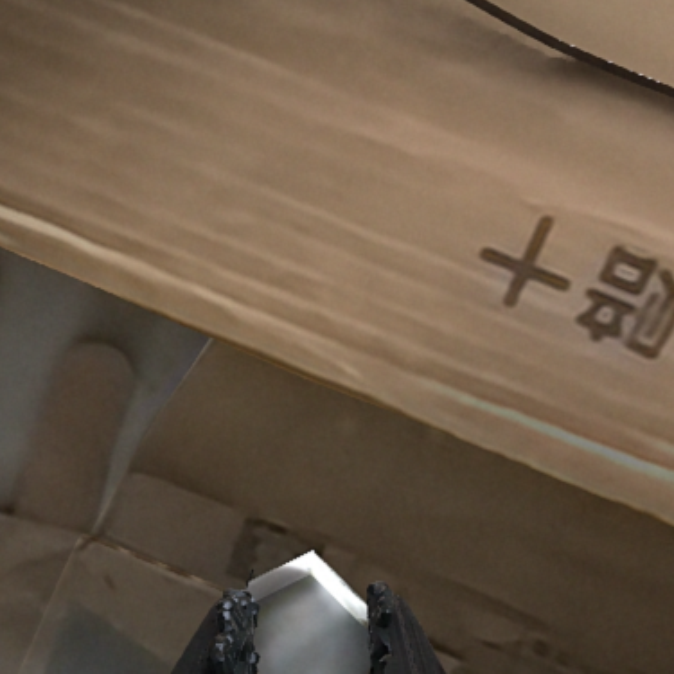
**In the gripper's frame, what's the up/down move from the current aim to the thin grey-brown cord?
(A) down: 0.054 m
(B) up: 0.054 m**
(B)

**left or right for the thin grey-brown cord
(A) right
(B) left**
(A)

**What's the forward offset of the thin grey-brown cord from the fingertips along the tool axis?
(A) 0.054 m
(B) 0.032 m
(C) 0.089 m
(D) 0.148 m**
(C)

